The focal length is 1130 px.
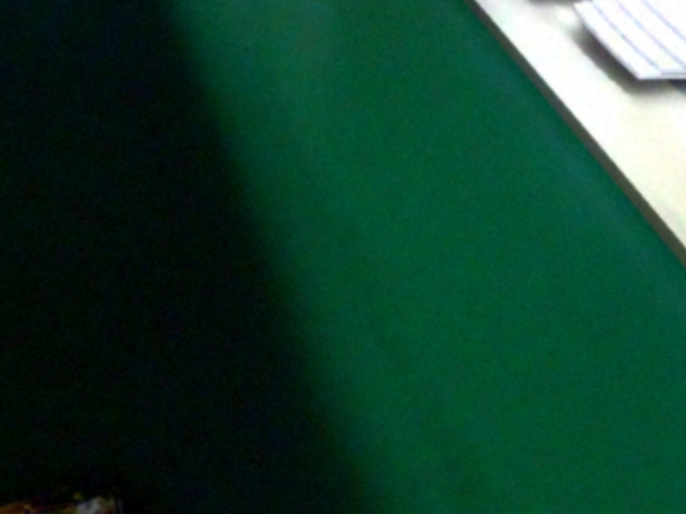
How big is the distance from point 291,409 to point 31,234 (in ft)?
0.40

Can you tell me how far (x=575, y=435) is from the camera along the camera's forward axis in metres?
0.30

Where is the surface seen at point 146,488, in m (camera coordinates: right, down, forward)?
(-0.051, 0.060, 0.299)

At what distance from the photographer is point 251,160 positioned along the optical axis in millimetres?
412

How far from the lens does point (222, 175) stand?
0.41m

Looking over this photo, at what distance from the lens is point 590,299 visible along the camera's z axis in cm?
34.4

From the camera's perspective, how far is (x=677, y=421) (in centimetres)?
30.4

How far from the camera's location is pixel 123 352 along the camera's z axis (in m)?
0.34

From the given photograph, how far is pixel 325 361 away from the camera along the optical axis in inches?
13.01

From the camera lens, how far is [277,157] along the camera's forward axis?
0.41 meters

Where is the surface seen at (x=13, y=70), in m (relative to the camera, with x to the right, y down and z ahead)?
(-0.134, -0.076, 0.471)

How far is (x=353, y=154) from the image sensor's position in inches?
16.18

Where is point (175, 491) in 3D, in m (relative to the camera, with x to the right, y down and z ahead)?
(-0.043, 0.061, 0.298)
